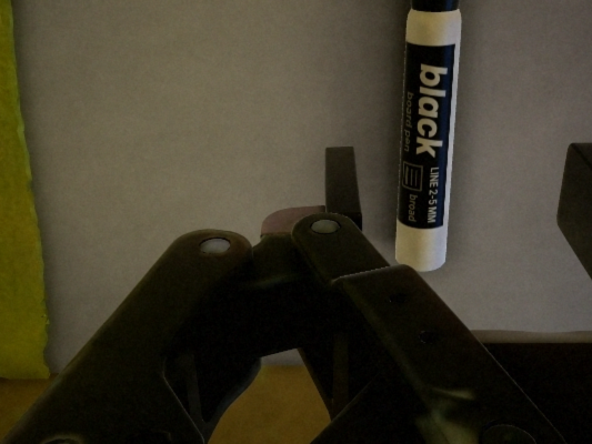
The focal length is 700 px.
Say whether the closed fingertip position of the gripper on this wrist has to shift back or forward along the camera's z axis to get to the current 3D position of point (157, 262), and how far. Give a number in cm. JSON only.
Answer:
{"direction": "back", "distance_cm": 5.5}

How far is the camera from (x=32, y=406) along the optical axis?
0.083 meters

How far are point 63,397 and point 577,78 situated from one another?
209 mm

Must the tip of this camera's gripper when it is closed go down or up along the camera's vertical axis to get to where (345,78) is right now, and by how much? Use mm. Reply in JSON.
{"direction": "up", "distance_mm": 39}

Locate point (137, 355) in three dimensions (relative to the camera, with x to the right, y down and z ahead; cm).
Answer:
(-2.1, 1.7, 9.1)

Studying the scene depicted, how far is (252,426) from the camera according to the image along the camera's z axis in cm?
26.9

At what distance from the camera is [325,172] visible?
0.479ft

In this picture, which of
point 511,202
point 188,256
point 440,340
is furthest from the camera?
point 511,202

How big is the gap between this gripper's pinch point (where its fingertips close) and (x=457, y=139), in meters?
0.088

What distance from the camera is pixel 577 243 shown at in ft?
0.501

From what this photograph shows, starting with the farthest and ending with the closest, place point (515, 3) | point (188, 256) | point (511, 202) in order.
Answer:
1. point (511, 202)
2. point (515, 3)
3. point (188, 256)

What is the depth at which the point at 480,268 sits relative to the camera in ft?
0.898

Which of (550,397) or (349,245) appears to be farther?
(349,245)

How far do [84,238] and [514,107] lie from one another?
0.553 ft

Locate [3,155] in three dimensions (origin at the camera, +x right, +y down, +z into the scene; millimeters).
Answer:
(-106, -24, 257)

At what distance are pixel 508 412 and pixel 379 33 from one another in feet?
0.592

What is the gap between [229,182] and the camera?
0.861ft

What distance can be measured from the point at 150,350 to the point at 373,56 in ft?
0.556

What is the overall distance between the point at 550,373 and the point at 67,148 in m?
0.211

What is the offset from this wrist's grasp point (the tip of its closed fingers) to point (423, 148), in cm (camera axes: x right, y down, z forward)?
(0.5, -1.4, 6.6)

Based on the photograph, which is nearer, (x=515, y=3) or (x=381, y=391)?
(x=381, y=391)

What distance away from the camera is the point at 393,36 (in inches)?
9.25

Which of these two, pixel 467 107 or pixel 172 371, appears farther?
pixel 467 107

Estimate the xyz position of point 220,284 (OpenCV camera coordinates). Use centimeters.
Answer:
(-1.2, 1.0, 10.8)

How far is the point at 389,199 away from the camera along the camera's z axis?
0.262 meters

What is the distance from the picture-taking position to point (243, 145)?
255 millimetres
